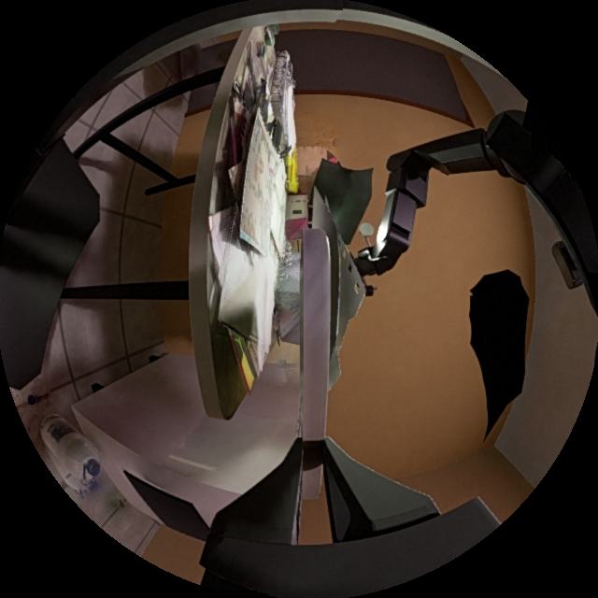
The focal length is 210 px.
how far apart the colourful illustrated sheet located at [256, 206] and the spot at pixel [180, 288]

17 cm.

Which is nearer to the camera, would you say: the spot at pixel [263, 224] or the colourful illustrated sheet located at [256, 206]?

The colourful illustrated sheet located at [256, 206].

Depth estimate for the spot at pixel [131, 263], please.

80 cm.

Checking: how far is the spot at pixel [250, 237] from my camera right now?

22 cm.

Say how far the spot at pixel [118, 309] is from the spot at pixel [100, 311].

11 cm.

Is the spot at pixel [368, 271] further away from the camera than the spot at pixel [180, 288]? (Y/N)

Y.

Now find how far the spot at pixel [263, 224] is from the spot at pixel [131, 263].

95 cm.

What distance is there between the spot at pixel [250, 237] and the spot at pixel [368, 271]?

39 cm.

